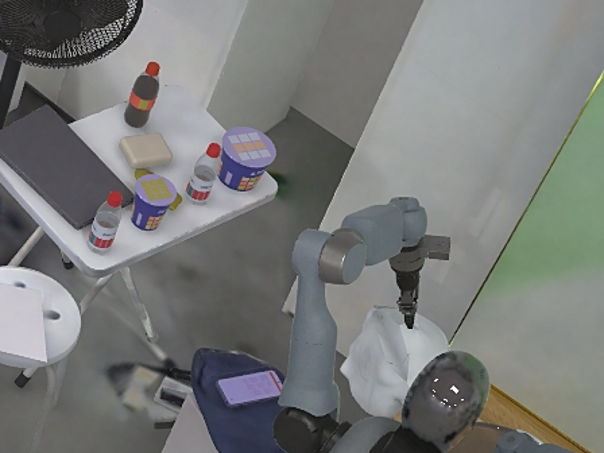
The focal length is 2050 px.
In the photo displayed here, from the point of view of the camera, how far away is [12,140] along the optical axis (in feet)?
16.05

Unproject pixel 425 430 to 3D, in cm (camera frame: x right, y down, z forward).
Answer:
(22.2, 36.8, 369.5)

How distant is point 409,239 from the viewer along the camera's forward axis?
13.442 ft

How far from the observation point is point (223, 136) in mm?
5006

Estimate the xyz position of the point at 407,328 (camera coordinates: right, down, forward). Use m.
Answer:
(0.223, 0.214, 4.323)

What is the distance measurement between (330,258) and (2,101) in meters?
1.77

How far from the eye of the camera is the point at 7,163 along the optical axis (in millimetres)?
4857

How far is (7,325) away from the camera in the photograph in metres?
4.86

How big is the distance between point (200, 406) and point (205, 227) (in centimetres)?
50.1

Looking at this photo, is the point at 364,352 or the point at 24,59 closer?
the point at 364,352

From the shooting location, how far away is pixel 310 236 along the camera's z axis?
12.450 ft

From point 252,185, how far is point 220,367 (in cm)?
54.8

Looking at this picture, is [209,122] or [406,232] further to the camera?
[209,122]

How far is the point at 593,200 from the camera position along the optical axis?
4.43 m

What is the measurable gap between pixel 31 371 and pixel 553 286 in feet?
4.86

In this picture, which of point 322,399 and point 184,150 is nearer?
point 322,399

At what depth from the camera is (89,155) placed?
4.94 meters
